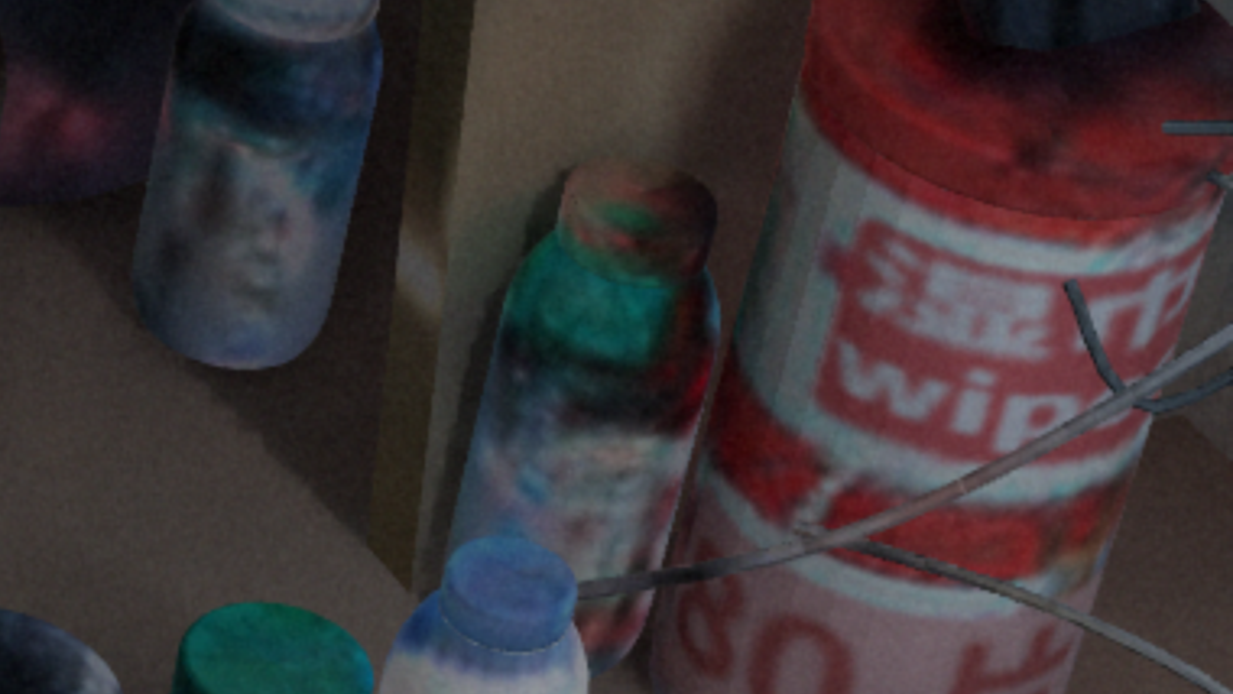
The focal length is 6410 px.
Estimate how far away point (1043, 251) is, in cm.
132.1
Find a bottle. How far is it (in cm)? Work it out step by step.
Pixel: (562, 342)
Edges: (493, 353), (703, 405)
Apparent span = sqrt((703 - 493)^2 + (405 - 353)^2) = 216 px
True span ≈ 4.7 cm
Distance from the camera = focal length * true span / apparent span = 6410 * 4.7 / 216 = 139.5 cm
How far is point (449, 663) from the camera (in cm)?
130.7
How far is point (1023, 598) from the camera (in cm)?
128.5
